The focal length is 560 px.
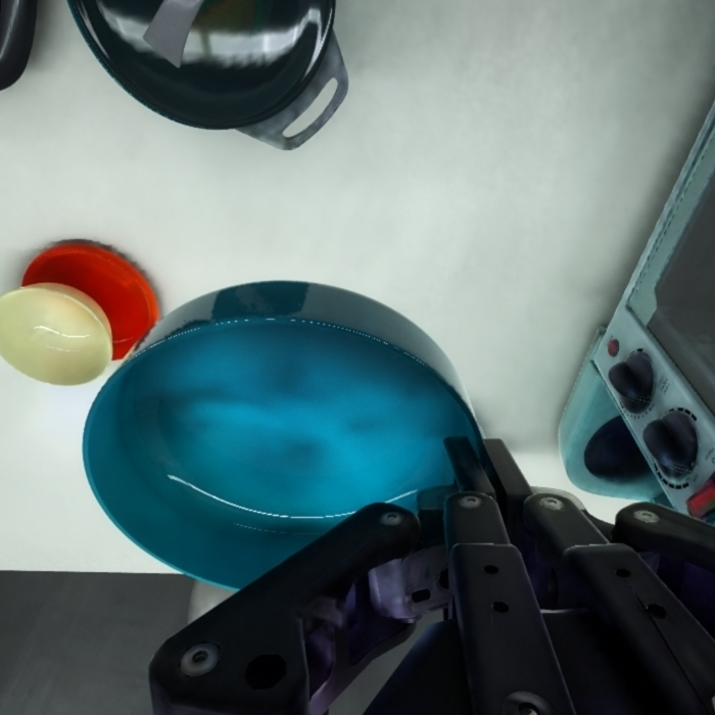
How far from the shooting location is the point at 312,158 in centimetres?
35.6

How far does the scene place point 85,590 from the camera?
82.5 cm

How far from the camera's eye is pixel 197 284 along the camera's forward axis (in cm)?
41.0

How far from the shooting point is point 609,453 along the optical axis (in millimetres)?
448

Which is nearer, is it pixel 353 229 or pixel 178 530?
pixel 178 530

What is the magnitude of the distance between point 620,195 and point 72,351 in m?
0.408

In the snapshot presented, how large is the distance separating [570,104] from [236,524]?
1.000 ft

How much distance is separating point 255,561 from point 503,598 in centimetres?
13.2

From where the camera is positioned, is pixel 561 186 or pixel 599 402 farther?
pixel 599 402

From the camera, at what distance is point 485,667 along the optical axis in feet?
0.235

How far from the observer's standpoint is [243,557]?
197mm

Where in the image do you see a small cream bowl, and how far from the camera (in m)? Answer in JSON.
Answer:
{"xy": [31, 337], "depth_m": 0.413}

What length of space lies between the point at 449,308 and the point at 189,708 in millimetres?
368

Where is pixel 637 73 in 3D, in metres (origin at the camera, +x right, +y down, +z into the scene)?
(0.164, -0.166, 0.325)

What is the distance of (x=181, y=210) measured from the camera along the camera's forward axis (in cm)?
37.7

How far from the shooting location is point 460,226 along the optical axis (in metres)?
0.381

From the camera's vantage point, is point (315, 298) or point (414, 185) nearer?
point (315, 298)

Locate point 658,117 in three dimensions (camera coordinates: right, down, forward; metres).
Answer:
(0.184, -0.147, 0.339)
